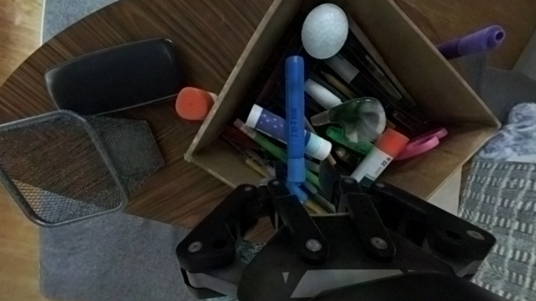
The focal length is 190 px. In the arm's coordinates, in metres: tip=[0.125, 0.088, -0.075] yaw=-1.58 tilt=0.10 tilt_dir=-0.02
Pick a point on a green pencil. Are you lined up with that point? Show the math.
Green pencil: at (255, 136)
Going straight down, the gripper lands at: (298, 167)
Offset right in the image ~ -0.041 m
Offset up in the image ~ 0.025 m
Image right, in the arm's axes = (cos(yaw), sin(yaw)) = (cos(-1.58), sin(-1.58)) = (-0.009, -1.000)
Image up, in the arm's axes = (-sin(yaw), cos(yaw)) = (1.000, -0.009)
Move = offset right * image right + offset up * image up = -0.041 * (-0.009, -1.000) + 0.025 * (1.000, -0.009) = (0.025, 0.041) m
Goal = tip + move = (0.125, 0.088) + (0.025, 0.041) = (0.150, 0.129) m
Distance to move = sqrt(0.025**2 + 0.041**2) = 0.048 m
Lined up (within 0.02 m)? 0.048 >= 0.02, so no
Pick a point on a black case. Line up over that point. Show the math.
Black case: at (117, 85)
Going straight down, the gripper lands at: (298, 167)
Offset right in the image ~ -0.198 m
Offset up in the image ~ 0.079 m
Image right, in the arm's axes = (cos(yaw), sin(yaw)) = (cos(-1.58), sin(-1.58)) = (-0.009, -1.000)
Image up, in the arm's axes = (-sin(yaw), cos(yaw)) = (1.000, -0.009)
Move = offset right * image right + offset up * image up = -0.198 * (-0.009, -1.000) + 0.079 * (1.000, -0.009) = (0.081, 0.197) m
Goal = tip + move = (0.125, 0.088) + (0.081, 0.197) = (0.206, 0.285) m
Distance to move = sqrt(0.081**2 + 0.197**2) = 0.213 m
Lined up already (within 0.02 m)? 0.213 >= 0.02, so no
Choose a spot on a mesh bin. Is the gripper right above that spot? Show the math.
Mesh bin: at (107, 138)
Going straight down, the gripper lands at: (298, 167)
Offset right in the image ~ -0.252 m
Offset up in the image ~ 0.013 m
Image right, in the arm's axes = (cos(yaw), sin(yaw)) = (cos(-1.58), sin(-1.58)) = (-0.009, -1.000)
Image up, in the arm's axes = (-sin(yaw), cos(yaw)) = (1.000, -0.009)
Move = offset right * image right + offset up * image up = -0.252 * (-0.009, -1.000) + 0.013 * (1.000, -0.009) = (0.015, 0.252) m
Goal = tip + move = (0.125, 0.088) + (0.015, 0.252) = (0.140, 0.340) m
Distance to move = sqrt(0.015**2 + 0.252**2) = 0.252 m
Lined up (within 0.02 m)? 0.252 >= 0.02, so no
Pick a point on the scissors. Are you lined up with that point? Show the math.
Scissors: at (412, 145)
Going straight down, the gripper lands at: (298, 167)
Offset right in the image ~ 0.142 m
Offset up in the image ~ 0.010 m
Image right, in the arm's axes = (cos(yaw), sin(yaw)) = (cos(-1.58), sin(-1.58)) = (-0.009, -1.000)
Image up, in the arm's axes = (-sin(yaw), cos(yaw)) = (1.000, -0.009)
Move = offset right * image right + offset up * image up = 0.142 * (-0.009, -1.000) + 0.010 * (1.000, -0.009) = (0.009, -0.142) m
Goal = tip + move = (0.125, 0.088) + (0.009, -0.142) = (0.134, -0.054) m
Distance to move = sqrt(0.009**2 + (-0.142)**2) = 0.142 m
Lined up (within 0.02 m)? 0.142 >= 0.02, so no
